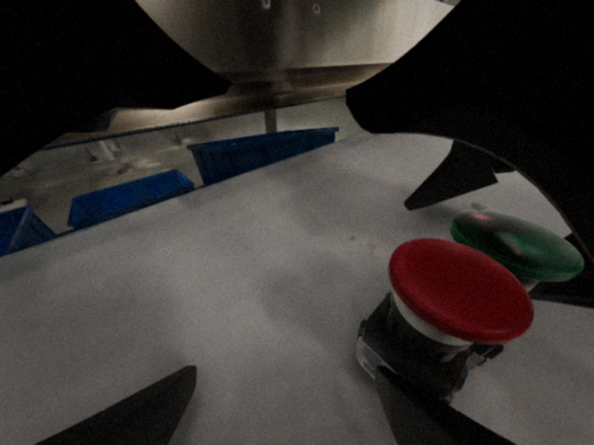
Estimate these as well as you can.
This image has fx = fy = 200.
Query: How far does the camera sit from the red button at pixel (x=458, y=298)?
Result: 57 mm.
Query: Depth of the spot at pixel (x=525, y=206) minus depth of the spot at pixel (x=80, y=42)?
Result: 222 mm.
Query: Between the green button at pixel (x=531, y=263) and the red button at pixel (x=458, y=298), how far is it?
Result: 34 mm.
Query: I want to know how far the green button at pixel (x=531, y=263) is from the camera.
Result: 66 mm.
